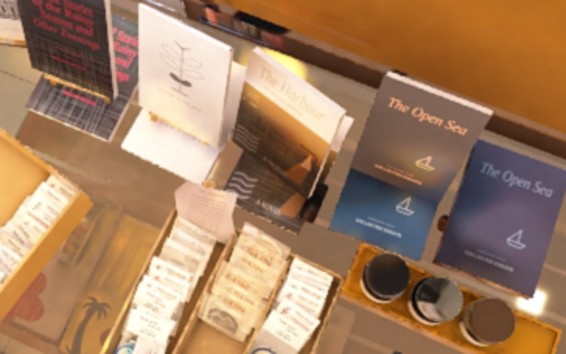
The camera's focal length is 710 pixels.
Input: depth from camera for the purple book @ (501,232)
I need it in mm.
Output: 1054 mm
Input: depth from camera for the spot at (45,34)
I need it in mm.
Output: 1018 mm
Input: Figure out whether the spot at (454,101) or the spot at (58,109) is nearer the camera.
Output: The spot at (454,101)
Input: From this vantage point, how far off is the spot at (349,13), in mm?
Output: 980 mm
